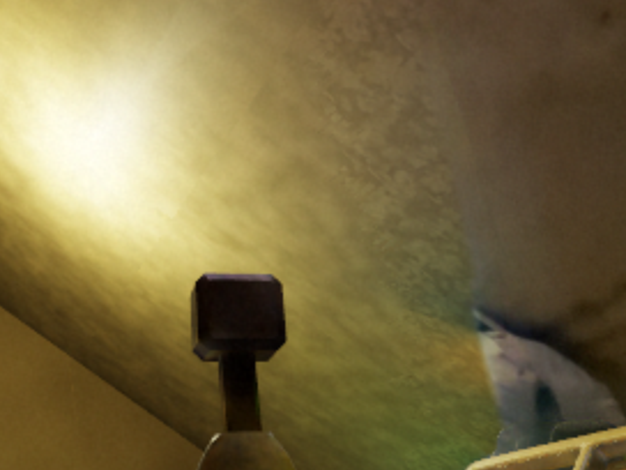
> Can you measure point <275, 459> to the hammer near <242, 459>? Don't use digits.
one centimetre
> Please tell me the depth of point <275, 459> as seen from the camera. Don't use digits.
twenty-two centimetres
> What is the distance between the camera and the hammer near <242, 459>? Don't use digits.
twenty-one centimetres
